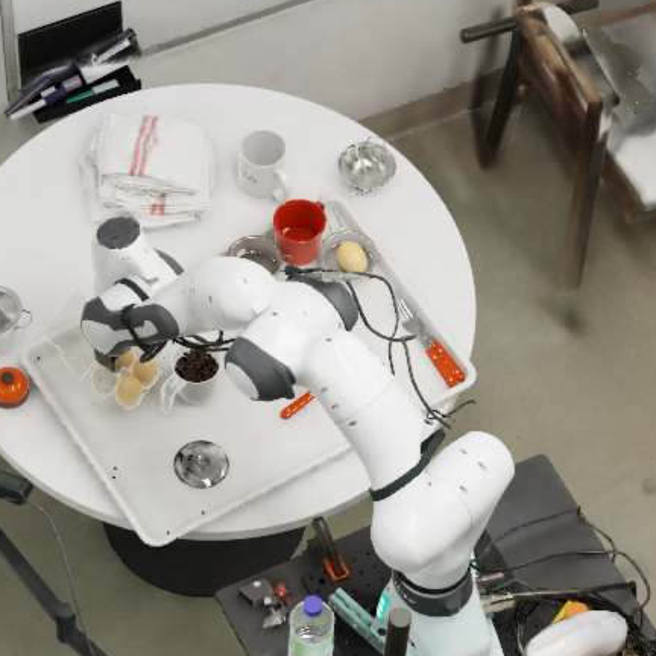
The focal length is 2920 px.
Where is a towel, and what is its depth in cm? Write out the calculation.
Pixel: (132, 145)
Endpoints: (88, 149), (204, 158)
Apparent size = sqrt((204 - 88)^2 + (158 - 149)^2) = 116 px
Real size: about 20.7 cm
Distance from the camera = focal length * real size / apparent size = 2920 * 20.7 / 116 = 521.1 cm
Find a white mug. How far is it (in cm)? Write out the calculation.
Pixel: (255, 169)
Endpoints: (264, 129), (264, 198)
Apparent size = 198 - 129 = 69 px
Real size: about 12.0 cm
Distance from the camera = focal length * real size / apparent size = 2920 * 12.0 / 69 = 507.8 cm
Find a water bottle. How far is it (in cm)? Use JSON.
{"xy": [310, 624], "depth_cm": 440.1}
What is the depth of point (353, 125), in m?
5.169
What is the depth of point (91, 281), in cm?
500.4
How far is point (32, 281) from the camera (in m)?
5.002
